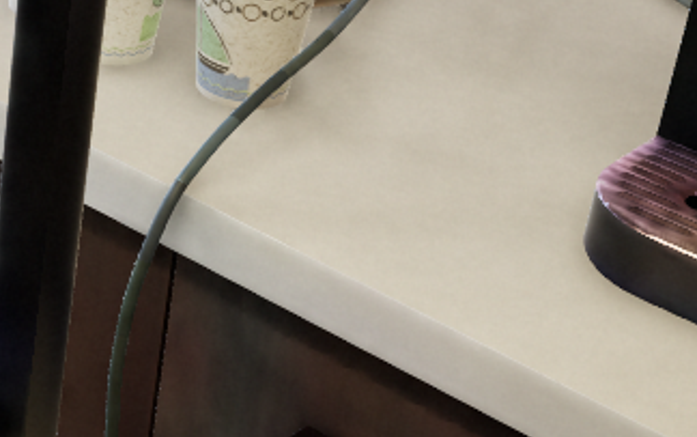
### Depth reading at pixel [265, 427]?
A. 1.205 m B. 0.643 m C. 0.343 m
A

### Looking at this photo, what's the depth of pixel [205, 231]?
A. 0.587 m B. 0.295 m C. 1.165 m D. 0.149 m
C

### What's the 3D distance pixel [265, 427] to pixel [24, 119]?
A. 0.268 m B. 0.132 m C. 1.115 m D. 0.547 m
D

### whether pixel [274, 390] is farther from the viewer than pixel [3, 308]
A. Yes B. No
A

### does pixel [41, 293] sit further than 0.5 m away from the lens
A. Yes B. No
A

